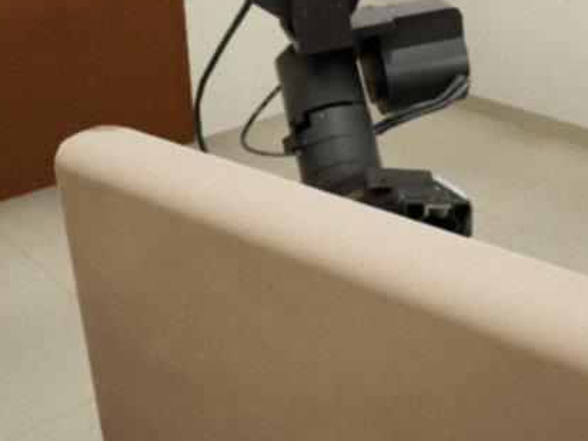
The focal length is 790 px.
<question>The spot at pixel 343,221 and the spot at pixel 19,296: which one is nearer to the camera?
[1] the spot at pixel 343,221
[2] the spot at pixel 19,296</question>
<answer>1</answer>
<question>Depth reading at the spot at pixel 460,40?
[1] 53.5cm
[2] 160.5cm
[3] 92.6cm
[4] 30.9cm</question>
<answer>1</answer>
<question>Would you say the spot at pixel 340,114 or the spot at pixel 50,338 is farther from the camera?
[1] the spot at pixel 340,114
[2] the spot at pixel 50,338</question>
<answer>2</answer>
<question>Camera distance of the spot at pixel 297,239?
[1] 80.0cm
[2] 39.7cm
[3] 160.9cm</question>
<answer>2</answer>
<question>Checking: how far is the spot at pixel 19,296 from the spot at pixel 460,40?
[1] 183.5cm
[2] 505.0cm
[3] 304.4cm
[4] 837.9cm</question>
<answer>1</answer>
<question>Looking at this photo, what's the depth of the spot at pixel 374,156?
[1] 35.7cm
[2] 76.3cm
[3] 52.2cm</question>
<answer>3</answer>
